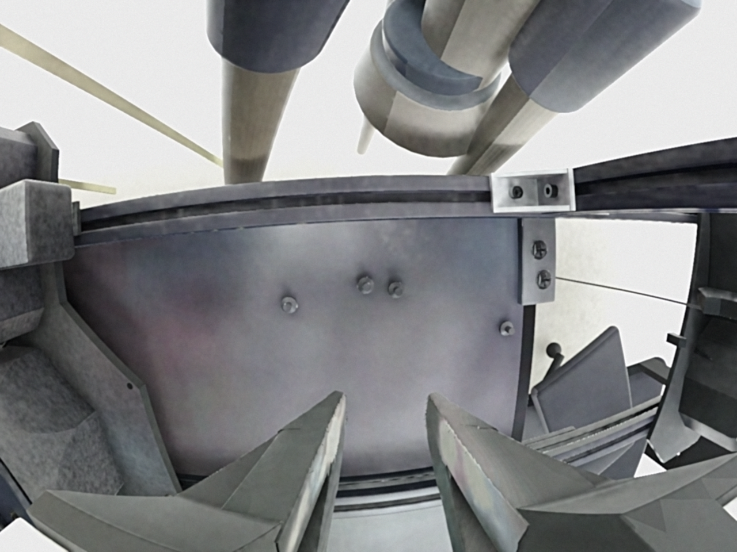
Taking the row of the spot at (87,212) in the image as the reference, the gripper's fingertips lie below it.
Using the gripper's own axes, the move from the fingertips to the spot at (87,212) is 6 inches left, 3 inches up and 2 inches forward.
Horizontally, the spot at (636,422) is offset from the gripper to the right.
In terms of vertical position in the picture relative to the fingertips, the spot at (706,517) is further down.
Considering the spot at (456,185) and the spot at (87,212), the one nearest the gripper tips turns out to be the spot at (456,185).
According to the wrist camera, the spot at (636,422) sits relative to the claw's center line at 3 inches down.
